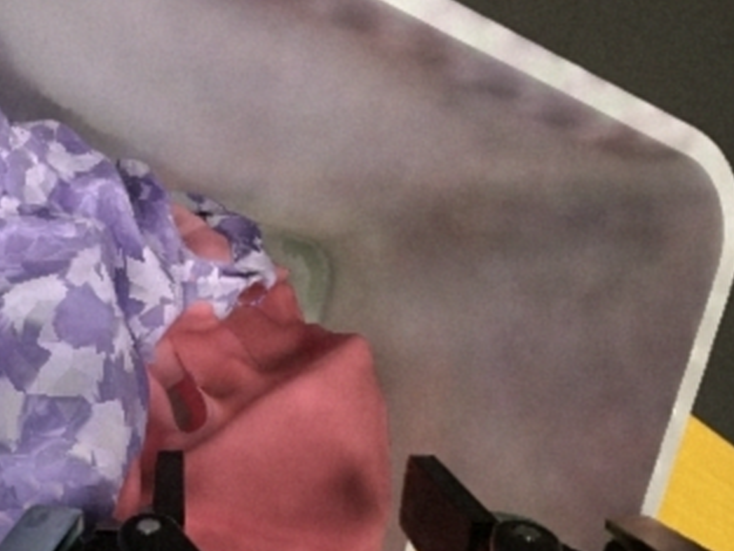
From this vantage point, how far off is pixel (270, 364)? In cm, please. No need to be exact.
Its depth is about 22 centimeters.
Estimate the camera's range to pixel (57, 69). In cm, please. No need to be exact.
Roughly 16 centimeters from the viewpoint.
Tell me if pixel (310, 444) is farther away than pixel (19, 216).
Yes
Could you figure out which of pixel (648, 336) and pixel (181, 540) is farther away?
Pixel (648, 336).
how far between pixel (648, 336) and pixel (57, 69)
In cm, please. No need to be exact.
About 16 centimeters apart.
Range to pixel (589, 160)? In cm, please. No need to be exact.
17 centimeters.
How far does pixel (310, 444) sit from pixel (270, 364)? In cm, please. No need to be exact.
Roughly 6 centimeters.
